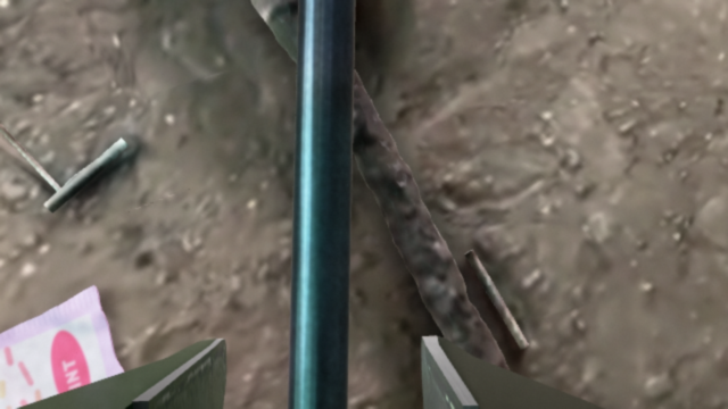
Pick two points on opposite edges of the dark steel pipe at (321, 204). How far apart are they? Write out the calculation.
Physical size ≈ 1.8 cm
Endpoints: (292, 203), (351, 205)
Size in pixels = √((351 - 292)² + (205 - 203)²) = 59 px
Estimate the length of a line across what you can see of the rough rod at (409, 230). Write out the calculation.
Physical size ≈ 1.5 cm
Endpoints: (392, 239), (431, 220)
Size in pixels = √((431 - 392)² + (239 - 220)²) = 43 px
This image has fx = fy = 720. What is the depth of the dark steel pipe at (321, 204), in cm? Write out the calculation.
Distance = focal length × physical size / size in pixels = 720 × 1.8 / 59 = 22.0 cm
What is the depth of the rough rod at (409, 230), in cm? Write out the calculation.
Distance = focal length × physical size / size in pixels = 720 × 1.5 / 43 = 25.1 cm
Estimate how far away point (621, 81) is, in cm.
27.1
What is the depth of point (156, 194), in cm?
25.2
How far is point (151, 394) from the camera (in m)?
0.131
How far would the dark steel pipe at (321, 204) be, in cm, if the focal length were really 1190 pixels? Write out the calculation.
Distance = focal length × physical size / size in pixels = 1190 × 1.8 / 59 = 36.3 cm
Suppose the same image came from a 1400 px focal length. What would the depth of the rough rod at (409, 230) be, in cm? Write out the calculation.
Distance = focal length × physical size / size in pixels = 1400 × 1.5 / 43 = 48.8 cm
